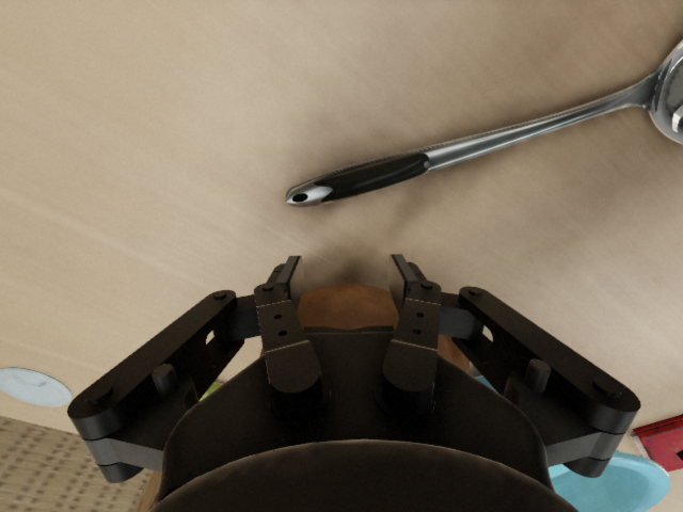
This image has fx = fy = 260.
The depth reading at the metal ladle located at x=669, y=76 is 145 mm.
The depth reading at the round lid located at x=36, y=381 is 294 mm.
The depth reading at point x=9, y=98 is 151 mm.
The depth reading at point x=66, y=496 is 508 mm.
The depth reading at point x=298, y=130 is 160 mm.
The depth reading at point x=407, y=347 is 68 mm.
